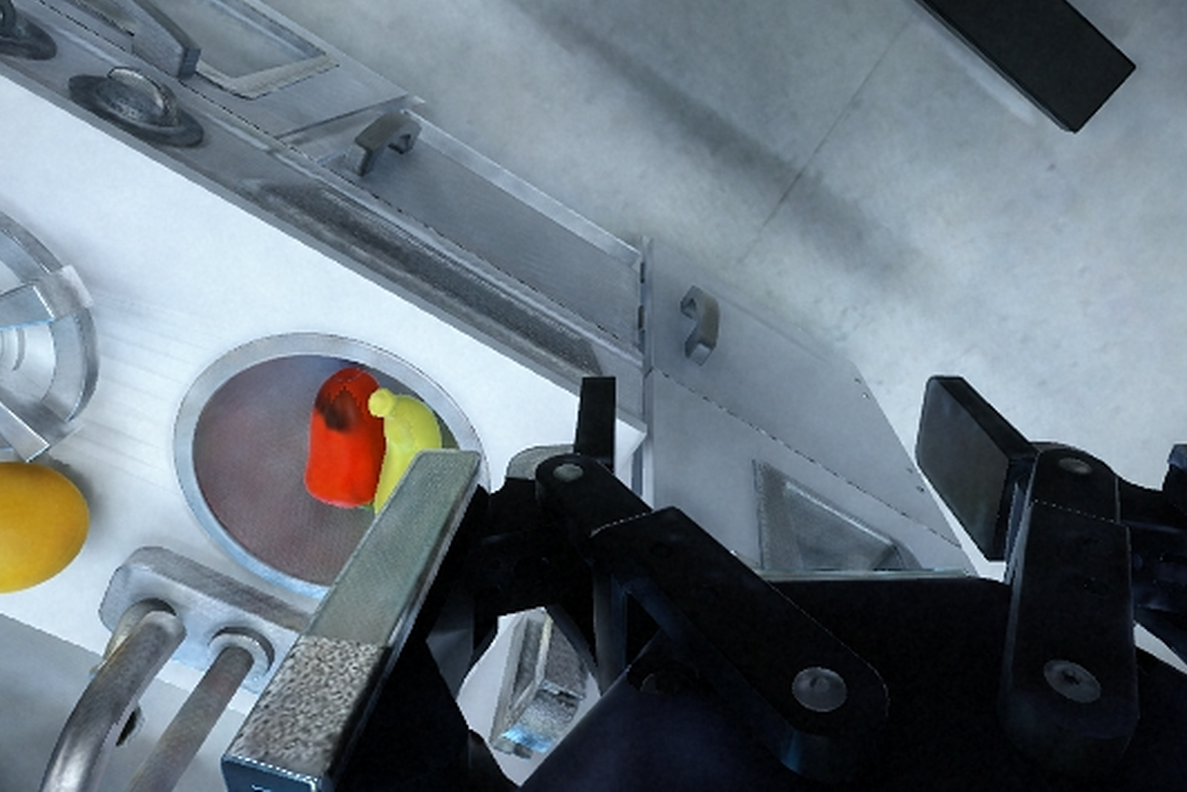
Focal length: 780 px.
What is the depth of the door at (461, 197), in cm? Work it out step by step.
True size: about 22.3 cm
Edges: (355, 136), (640, 302)
Size in pixels = sqrt((640 - 355)^2 + (302 - 136)^2) = 330 px
Distance = focal length * true size / size in pixels = 780 * 22.3 / 330 = 52.7 cm
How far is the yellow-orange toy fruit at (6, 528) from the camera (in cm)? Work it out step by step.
True size: about 6.2 cm
Edges: (6, 461), (6, 593)
Size in pixels = 593 - 461 = 132 px
Distance = focal length * true size / size in pixels = 780 * 6.2 / 132 = 36.6 cm
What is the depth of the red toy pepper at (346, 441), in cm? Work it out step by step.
True size: about 7.7 cm
Edges: (340, 506), (355, 368)
Size in pixels = sqrt((355 - 340)^2 + (506 - 368)^2) = 139 px
Distance = focal length * true size / size in pixels = 780 * 7.7 / 139 = 43.2 cm
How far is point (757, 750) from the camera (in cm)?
7.8
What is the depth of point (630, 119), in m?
0.752
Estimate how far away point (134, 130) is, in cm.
35.6
